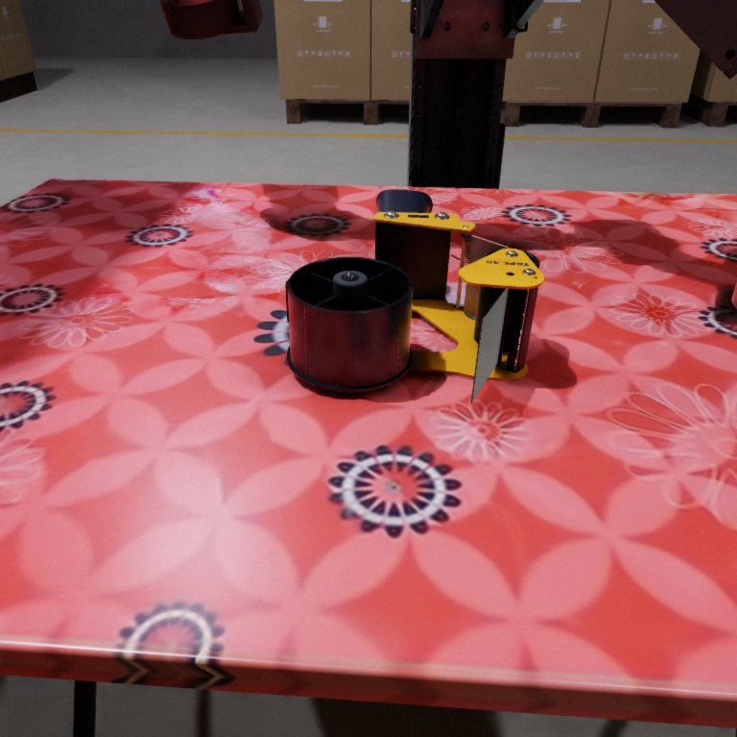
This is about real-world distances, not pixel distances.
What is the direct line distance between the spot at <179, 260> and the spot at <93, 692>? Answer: roughly 476 millimeters
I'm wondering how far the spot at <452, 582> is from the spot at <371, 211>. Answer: roughly 480 millimeters
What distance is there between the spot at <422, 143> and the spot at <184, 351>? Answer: roughly 754 millimeters
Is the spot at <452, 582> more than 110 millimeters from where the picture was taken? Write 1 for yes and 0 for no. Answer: 1
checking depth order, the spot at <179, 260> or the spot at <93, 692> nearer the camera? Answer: the spot at <179, 260>
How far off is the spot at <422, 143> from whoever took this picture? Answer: roughly 1065 millimeters
